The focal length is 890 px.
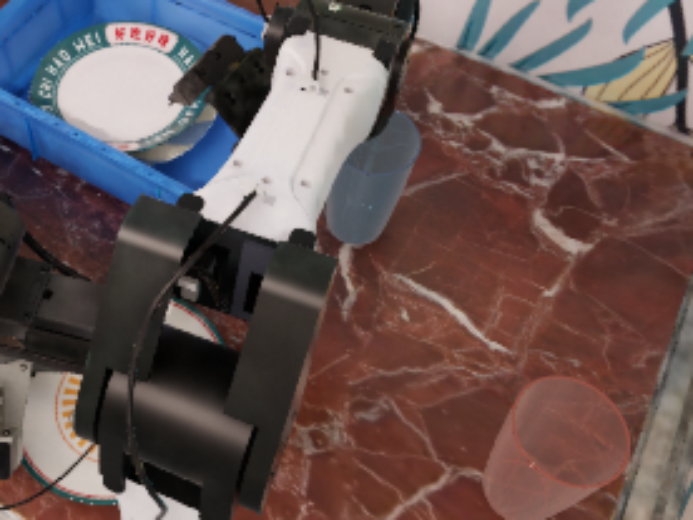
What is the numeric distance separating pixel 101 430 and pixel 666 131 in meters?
0.878

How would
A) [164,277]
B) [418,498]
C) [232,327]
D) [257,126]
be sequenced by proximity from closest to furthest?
[164,277], [257,126], [418,498], [232,327]

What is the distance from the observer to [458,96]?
1.048m

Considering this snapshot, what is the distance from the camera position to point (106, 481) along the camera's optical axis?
421 millimetres

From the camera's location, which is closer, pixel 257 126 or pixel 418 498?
pixel 257 126

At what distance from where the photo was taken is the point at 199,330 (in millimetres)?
813

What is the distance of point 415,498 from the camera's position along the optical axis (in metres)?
0.803

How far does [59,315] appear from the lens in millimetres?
593

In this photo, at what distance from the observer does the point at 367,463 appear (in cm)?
81.2

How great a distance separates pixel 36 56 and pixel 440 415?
1.932ft

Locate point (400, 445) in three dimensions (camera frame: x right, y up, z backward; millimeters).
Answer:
(42, -161, -825)

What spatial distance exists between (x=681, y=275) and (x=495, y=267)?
0.182 m

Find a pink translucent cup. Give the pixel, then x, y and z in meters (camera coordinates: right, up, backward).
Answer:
[538,473], at (0.131, -0.148, -0.686)

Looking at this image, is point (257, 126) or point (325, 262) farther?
point (257, 126)

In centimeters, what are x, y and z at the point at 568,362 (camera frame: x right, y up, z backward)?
(20.0, -9.2, -89.0)

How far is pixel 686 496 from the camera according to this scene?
0.889 meters

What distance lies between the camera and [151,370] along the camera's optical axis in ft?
1.261

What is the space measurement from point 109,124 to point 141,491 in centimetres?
59.7
